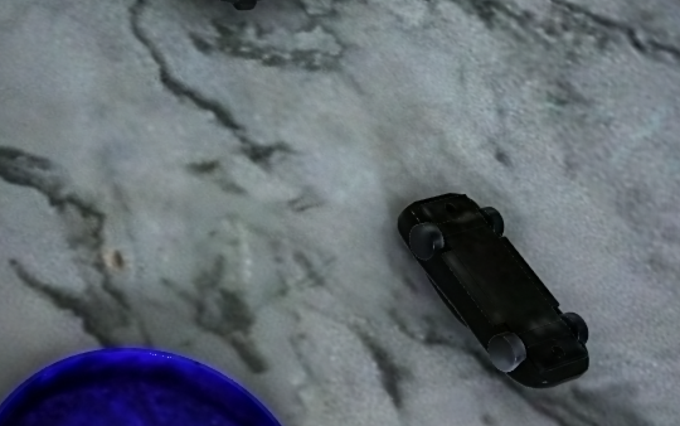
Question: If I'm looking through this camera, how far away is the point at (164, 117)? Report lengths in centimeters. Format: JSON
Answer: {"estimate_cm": 44.4}

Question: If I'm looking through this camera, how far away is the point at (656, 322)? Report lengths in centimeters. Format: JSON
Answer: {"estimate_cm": 46.6}

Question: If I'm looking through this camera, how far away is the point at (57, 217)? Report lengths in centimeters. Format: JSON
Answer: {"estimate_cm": 40.8}

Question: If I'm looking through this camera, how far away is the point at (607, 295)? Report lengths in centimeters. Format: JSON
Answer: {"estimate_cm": 46.6}

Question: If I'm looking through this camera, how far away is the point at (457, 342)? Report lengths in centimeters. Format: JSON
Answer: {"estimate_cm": 43.2}

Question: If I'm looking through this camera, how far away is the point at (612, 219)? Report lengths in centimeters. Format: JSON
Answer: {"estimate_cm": 48.8}

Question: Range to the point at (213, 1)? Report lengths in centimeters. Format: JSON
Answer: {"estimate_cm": 48.3}

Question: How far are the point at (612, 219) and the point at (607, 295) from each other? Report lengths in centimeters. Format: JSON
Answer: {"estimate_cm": 3.3}

